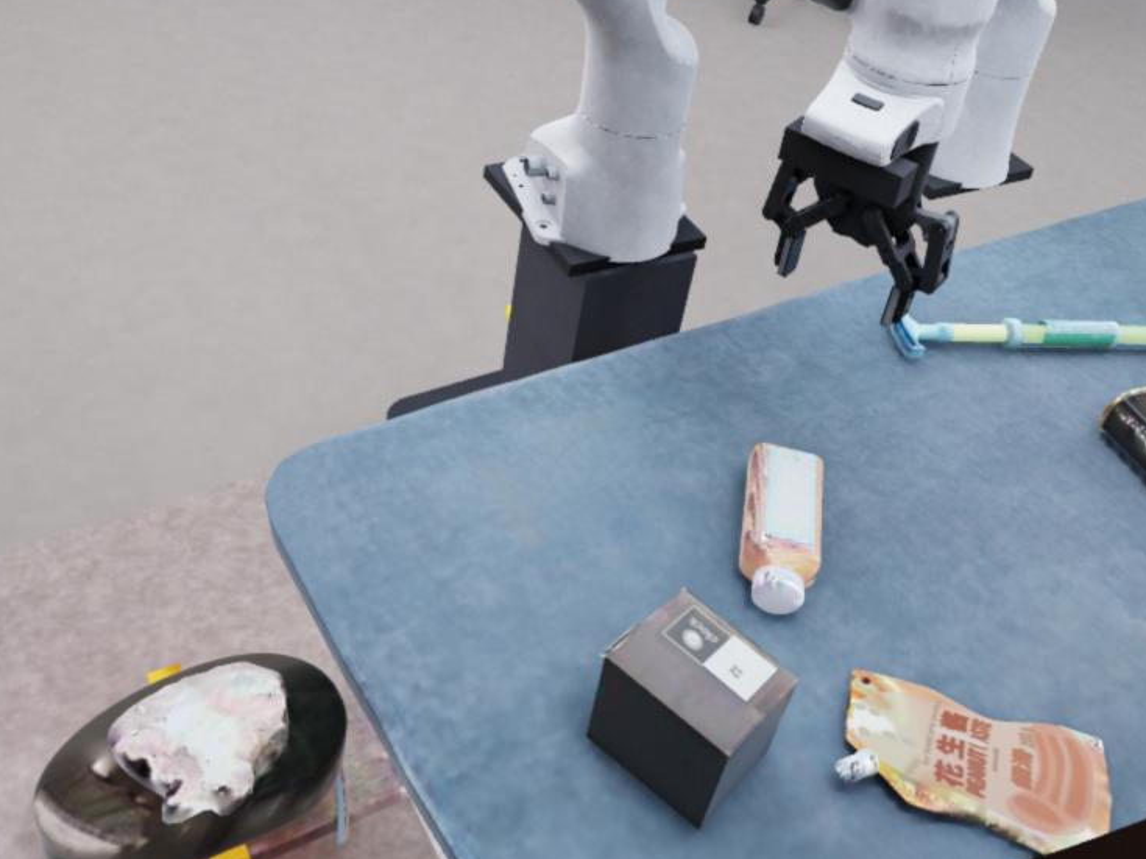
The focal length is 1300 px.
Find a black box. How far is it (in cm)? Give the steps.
Pixel: (654, 682)
Edge pixels: (626, 770), (742, 632)
Apparent span = √((742 - 626)² + (770 - 632)²) = 180 px
Actual span ≈ 12.4 cm
Depth = focal length · actual span / apparent span = 1300 · 12.4 / 180 = 89.6 cm
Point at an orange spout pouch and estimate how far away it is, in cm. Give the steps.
Pixel: (934, 764)
Edge pixels: (845, 730), (1111, 807)
Apparent span = √((1111 - 845)² + (807 - 730)²) = 277 px
Actual span ≈ 18.5 cm
Depth = focal length · actual span / apparent span = 1300 · 18.5 / 277 = 86.8 cm
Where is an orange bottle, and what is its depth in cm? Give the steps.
Pixel: (780, 533)
Edge pixels: (743, 511), (821, 518)
Apparent span = √((821 - 743)² + (518 - 511)²) = 78 px
Actual span ≈ 6.3 cm
Depth = focal length · actual span / apparent span = 1300 · 6.3 / 78 = 105.0 cm
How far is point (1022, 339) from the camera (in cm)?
132.6
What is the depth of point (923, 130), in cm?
88.5
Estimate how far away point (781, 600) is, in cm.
100.9
